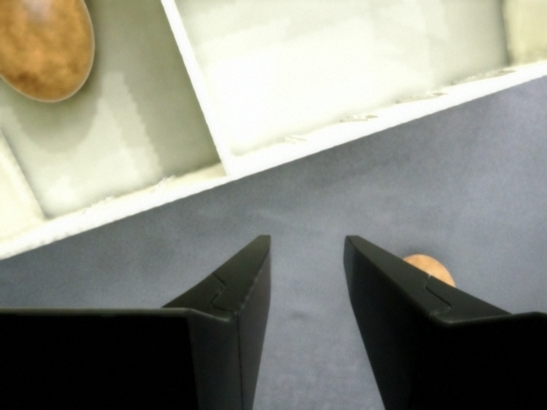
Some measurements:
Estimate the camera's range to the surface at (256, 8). approximately 17.7cm
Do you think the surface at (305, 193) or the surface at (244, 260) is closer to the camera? the surface at (244, 260)
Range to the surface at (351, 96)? approximately 19.3cm
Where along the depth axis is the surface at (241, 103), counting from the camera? approximately 18.7cm
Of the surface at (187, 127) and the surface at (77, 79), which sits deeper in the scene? the surface at (187, 127)
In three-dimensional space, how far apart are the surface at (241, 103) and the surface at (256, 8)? approximately 4.9cm
